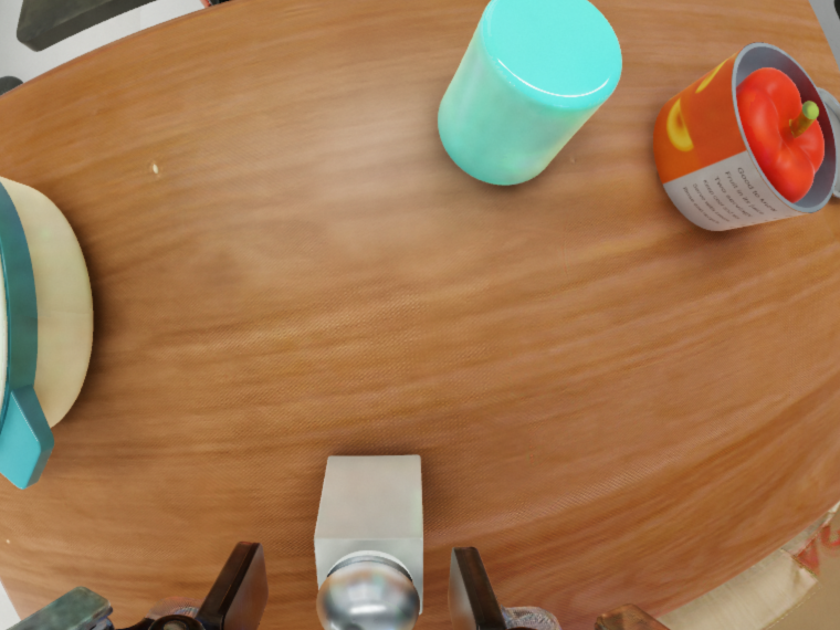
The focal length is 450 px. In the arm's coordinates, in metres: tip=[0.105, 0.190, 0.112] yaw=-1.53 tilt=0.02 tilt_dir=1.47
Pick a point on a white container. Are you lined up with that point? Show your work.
White container: at (375, 503)
Where the gripper would land: (365, 494)
Gap right in the picture ≈ 0.005 m
Gap up in the picture ≈ 0.016 m
Picture right, in the arm's axes = (cos(yaw), sin(yaw)) = (cos(-1.53), sin(-1.53)) = (0.041, -0.999)
Picture up, in the arm's axes = (-sin(yaw), cos(yaw)) = (0.999, 0.041)
Move = gap right · picture right + gap up · picture up = 0.005 · (0.041, -0.999) + 0.016 · (0.999, 0.041) = (0.016, -0.004) m
New position = tip + move = (0.105, 0.190) + (0.016, -0.004) = (0.121, 0.186) m
Length of the move = √(0.016² + (-0.004)²) = 0.016 m
Lined up (within 0.02 m)? 0.016 < 0.02, so yes
